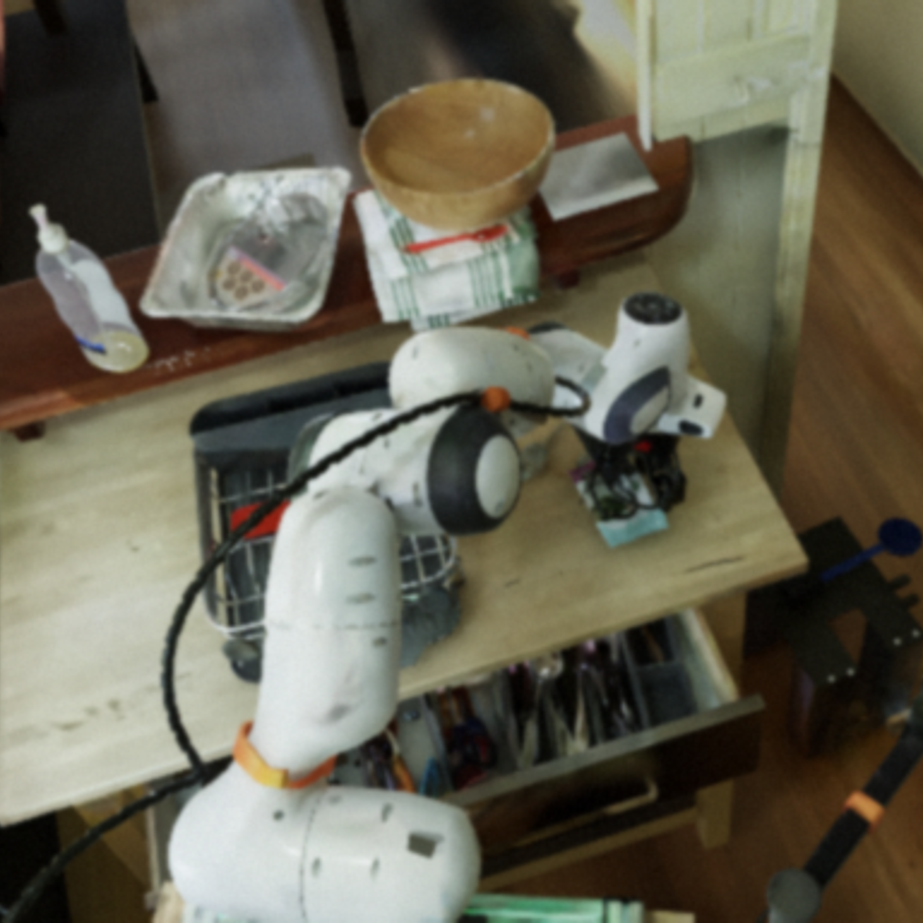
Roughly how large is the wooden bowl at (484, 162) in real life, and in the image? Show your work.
Real span ~ 28.0 cm
Opposite edges: (360, 156), (552, 156)
Span in the image = 552 - 360 = 192 px
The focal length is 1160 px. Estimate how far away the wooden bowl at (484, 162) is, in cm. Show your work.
Distance = focal length * real span / span in the image = 1160 * 28.0 / 192 = 169.2 cm
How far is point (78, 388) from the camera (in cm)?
163.2
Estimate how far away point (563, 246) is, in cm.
170.1
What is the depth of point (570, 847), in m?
2.032
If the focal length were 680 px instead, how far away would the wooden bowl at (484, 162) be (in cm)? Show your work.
Distance = focal length * real span / span in the image = 680 * 28.0 / 192 = 99.2 cm
